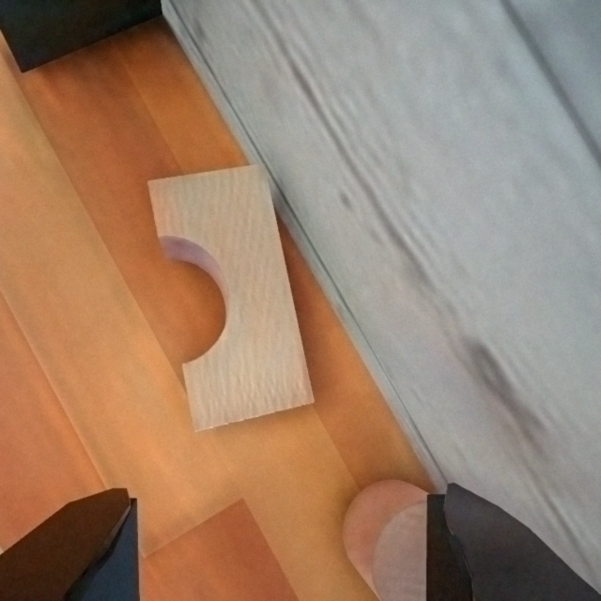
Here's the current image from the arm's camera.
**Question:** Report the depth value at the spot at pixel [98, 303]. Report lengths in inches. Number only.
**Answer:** 6.3

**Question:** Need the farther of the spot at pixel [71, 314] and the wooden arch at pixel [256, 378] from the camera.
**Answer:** spot at pixel [71, 314]

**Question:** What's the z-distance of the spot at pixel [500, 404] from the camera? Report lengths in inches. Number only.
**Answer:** 3.9

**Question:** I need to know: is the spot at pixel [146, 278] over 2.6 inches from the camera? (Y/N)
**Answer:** Y.

